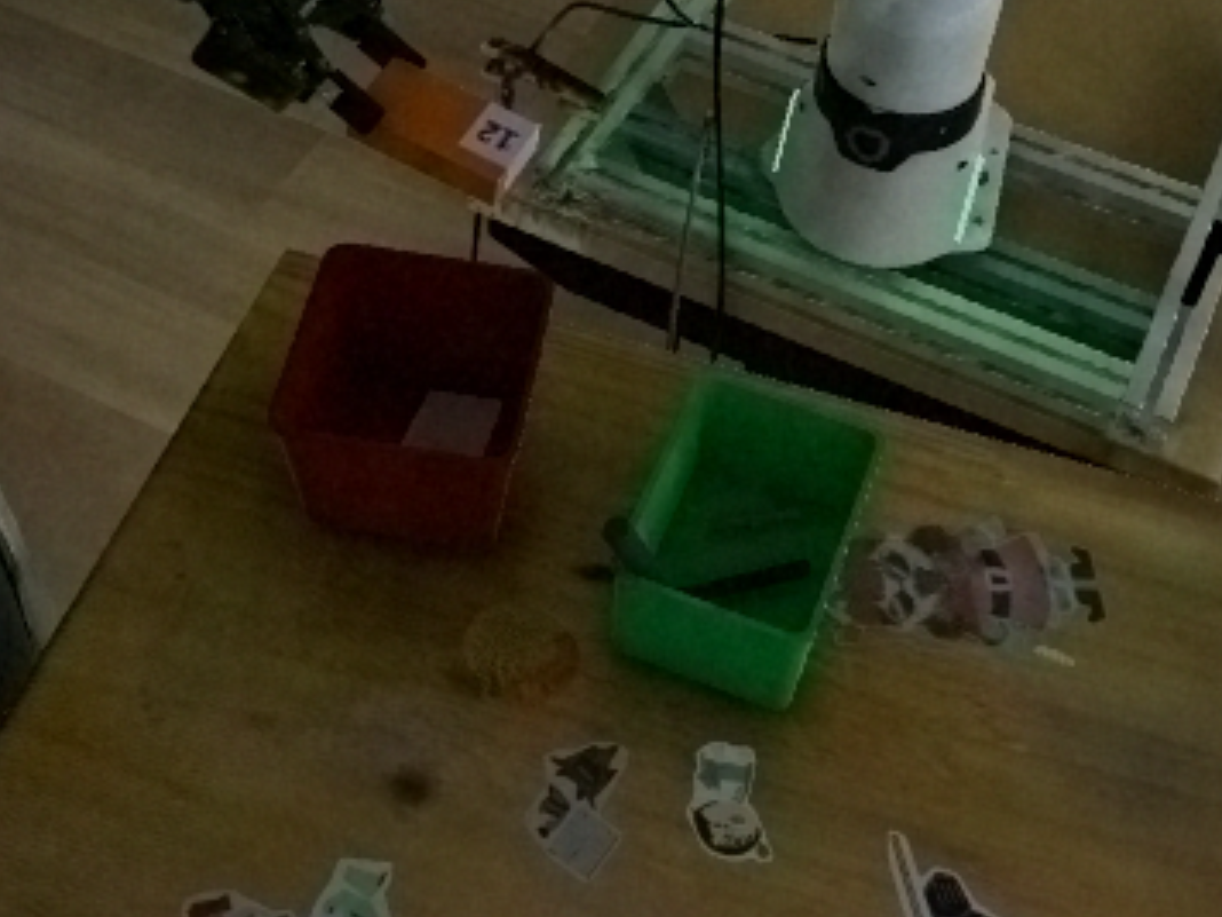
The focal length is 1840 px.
For the red tub at 403,321, the width is 132 mm.
The real-world distance between the red tub at 403,321 and the orange carton at 482,159 is approximately 106 mm.
